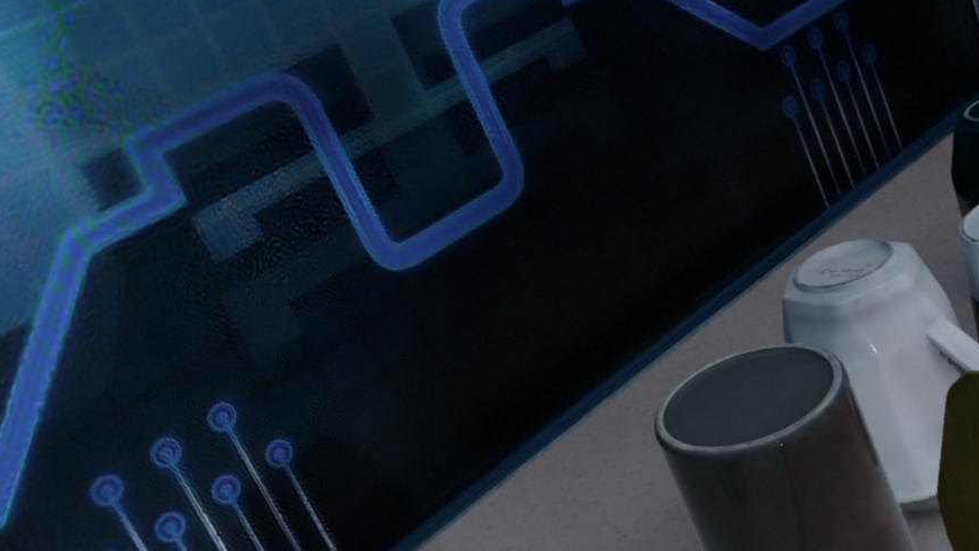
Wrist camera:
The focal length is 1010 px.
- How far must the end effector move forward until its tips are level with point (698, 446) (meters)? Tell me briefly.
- Roughly 0.255 m.
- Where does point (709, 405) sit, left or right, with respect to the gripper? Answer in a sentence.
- I'm going with right.
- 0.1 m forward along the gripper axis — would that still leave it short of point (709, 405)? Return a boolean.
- true
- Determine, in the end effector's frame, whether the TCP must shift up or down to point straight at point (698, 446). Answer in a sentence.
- For pointing at point (698, 446), the required vertical shift in the gripper frame is down.
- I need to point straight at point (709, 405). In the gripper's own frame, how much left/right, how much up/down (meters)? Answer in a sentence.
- Move 0.089 m to the right and 0.120 m down.
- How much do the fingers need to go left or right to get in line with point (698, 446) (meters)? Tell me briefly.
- From here, 0.079 m to the right.
